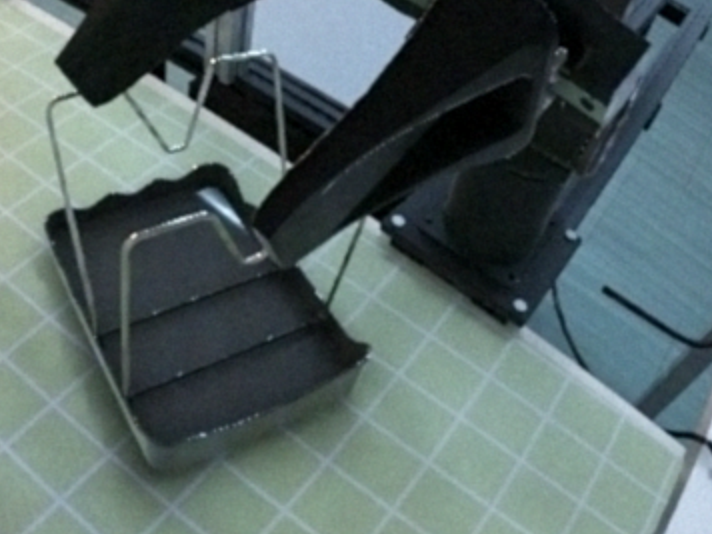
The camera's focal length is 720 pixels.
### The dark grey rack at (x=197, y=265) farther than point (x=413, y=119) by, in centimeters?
32.5 centimeters

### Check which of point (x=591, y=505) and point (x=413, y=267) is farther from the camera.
Point (x=413, y=267)

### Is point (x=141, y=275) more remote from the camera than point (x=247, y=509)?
Yes

